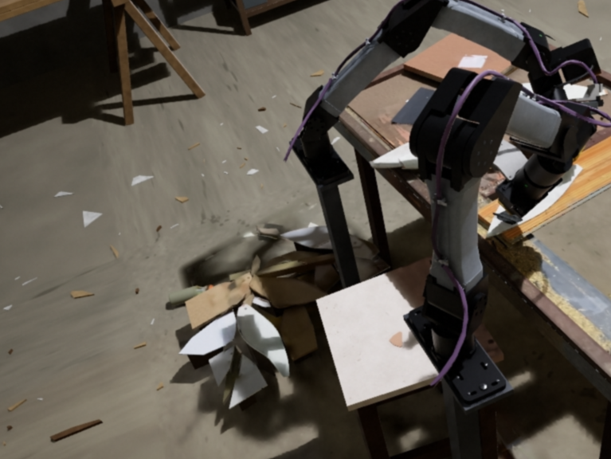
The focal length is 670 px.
the depth at the spot at pixel (499, 126)? A rough figure will do.
81cm.
What depth does the camera see the brown petal offcut located at (286, 294) at? A rough figure will do.
201cm.
Could you estimate how far the white petal offcut located at (213, 331) is from the camera? A rough figure will do.
192cm.
In this image, which is closer: the spot at pixel (430, 166) or the spot at pixel (556, 50)?
The spot at pixel (430, 166).
